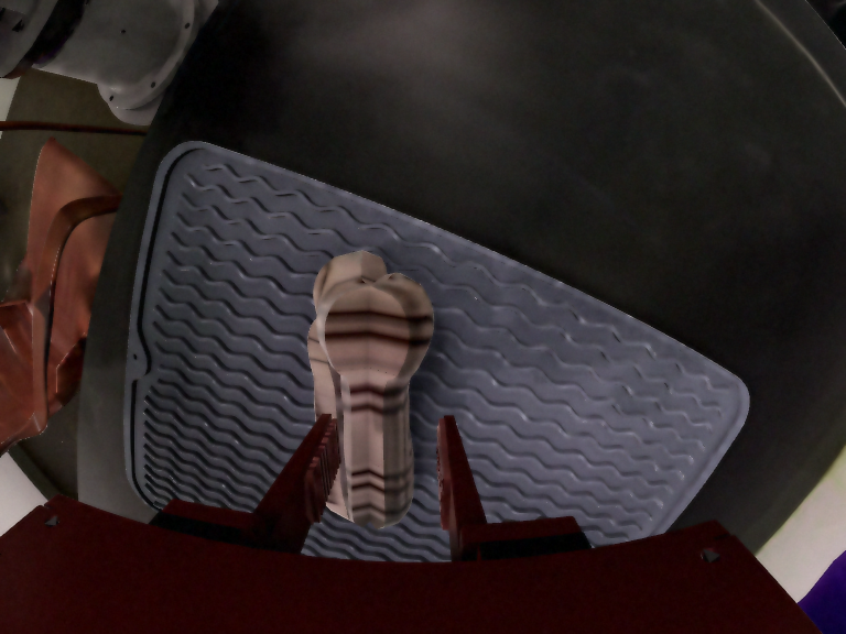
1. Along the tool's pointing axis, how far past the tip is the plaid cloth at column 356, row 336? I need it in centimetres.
~1.7 centimetres
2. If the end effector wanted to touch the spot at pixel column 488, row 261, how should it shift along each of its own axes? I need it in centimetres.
right: 4.6 centimetres; up: 6.8 centimetres; forward: 5.1 centimetres
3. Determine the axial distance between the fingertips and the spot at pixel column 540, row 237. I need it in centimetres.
~4.9 centimetres
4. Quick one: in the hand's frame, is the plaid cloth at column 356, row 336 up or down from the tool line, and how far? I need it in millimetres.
up: 39 millimetres
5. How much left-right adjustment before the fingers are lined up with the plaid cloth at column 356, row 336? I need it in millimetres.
left: 13 millimetres
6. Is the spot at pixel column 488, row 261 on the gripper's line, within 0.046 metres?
nope
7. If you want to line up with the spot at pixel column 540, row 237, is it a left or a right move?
right
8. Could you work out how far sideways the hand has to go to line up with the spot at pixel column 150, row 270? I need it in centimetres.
left: 15.9 centimetres
